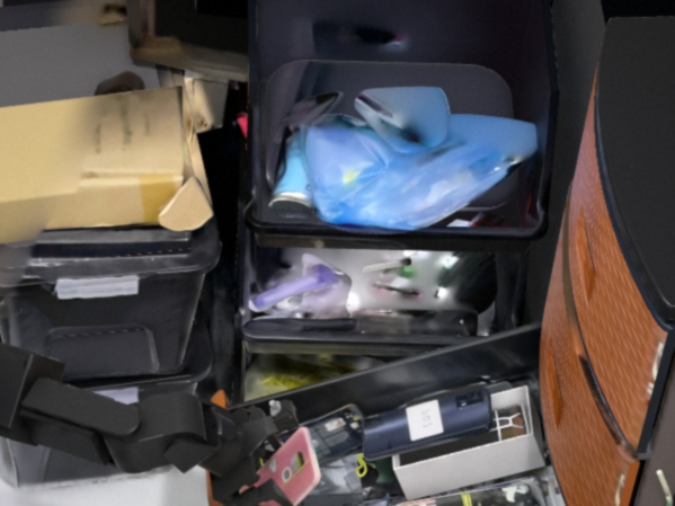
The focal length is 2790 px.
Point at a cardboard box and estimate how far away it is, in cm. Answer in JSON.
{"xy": [95, 154], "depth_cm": 340.4}
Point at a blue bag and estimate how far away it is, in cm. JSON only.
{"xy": [437, 187], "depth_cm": 342.5}
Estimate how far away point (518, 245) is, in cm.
347.8
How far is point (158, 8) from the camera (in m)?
3.597
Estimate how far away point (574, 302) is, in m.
3.139
